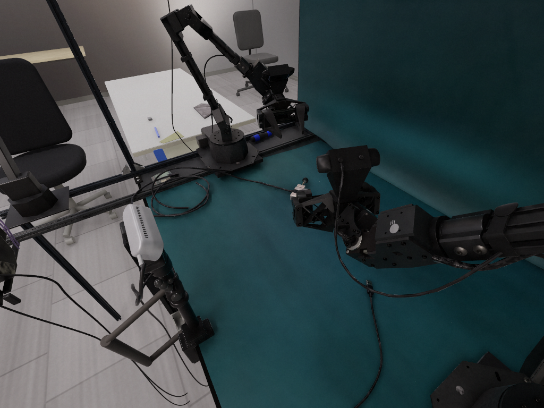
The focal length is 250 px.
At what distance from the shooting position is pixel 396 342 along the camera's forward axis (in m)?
0.460

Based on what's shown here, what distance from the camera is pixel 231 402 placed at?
405 millimetres

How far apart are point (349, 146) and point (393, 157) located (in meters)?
0.176

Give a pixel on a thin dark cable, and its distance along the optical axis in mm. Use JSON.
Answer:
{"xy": [373, 384], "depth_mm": 411}

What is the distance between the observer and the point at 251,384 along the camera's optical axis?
1.385 feet

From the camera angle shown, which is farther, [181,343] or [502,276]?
[502,276]

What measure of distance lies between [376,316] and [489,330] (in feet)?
0.658

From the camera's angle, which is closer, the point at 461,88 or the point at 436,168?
the point at 461,88

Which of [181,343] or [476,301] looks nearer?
[181,343]

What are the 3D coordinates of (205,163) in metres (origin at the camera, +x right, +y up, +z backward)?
(-0.238, 0.145, -0.896)

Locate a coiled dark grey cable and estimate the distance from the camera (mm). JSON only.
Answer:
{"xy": [206, 195], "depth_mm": 797}

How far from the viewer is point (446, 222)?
241 mm

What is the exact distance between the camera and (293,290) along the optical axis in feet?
1.794

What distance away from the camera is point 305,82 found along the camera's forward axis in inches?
40.87

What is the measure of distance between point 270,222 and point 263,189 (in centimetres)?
15.4

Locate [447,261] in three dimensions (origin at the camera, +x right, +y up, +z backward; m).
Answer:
(0.156, -0.051, -0.223)

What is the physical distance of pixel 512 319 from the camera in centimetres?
48.1

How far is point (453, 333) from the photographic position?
0.466 metres

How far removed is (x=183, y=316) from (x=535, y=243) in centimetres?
45.5
